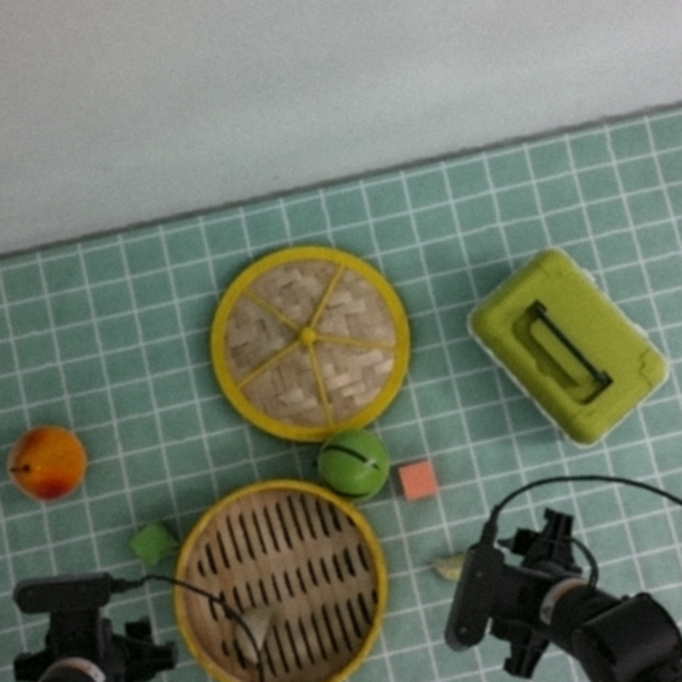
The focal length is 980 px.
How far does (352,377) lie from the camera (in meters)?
1.066

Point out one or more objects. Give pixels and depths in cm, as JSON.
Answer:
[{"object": "orange red pear", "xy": [44, 455], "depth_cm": 102.0}, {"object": "green striped ball", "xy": [356, 475], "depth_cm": 100.7}, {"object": "green block", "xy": [152, 543], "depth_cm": 104.8}, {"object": "storage box", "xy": [590, 368], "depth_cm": 97.2}, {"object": "woven bamboo steamer lid", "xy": [338, 359], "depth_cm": 106.5}, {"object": "orange pink cube", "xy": [422, 477], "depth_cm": 104.2}]

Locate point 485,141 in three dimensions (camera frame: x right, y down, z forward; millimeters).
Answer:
(167, -231, 1133)

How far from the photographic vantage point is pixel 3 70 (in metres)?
0.710

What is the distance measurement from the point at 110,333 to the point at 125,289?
0.053 metres

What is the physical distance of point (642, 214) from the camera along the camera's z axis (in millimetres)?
1101

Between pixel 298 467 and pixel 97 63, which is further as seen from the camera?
pixel 298 467

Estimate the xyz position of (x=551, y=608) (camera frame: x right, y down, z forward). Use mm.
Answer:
(164, 210, 772)

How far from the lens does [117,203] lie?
1.059 meters

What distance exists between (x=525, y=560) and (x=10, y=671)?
1.920 ft

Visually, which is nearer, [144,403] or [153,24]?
[153,24]

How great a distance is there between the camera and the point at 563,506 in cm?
106.5

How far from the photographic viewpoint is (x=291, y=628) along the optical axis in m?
1.034

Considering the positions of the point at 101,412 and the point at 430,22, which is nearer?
the point at 430,22

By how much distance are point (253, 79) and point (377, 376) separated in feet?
1.232

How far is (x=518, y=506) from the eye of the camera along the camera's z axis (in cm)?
106.7

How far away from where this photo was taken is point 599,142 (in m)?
1.114

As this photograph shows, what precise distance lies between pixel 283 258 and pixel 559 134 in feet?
1.207
